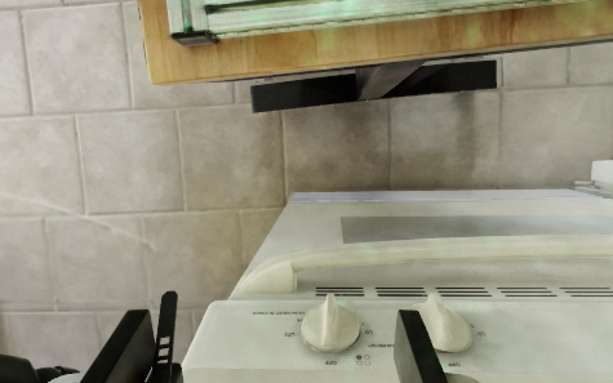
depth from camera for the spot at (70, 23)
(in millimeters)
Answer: roughly 1151 mm
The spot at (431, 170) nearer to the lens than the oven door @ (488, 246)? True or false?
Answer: false
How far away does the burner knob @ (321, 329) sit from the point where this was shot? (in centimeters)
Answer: roughly 32.6 cm
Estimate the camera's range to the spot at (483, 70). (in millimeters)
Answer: roughly 981 mm
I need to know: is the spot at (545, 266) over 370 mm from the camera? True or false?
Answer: true
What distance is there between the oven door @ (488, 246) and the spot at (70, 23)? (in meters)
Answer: roughly 1.265 m
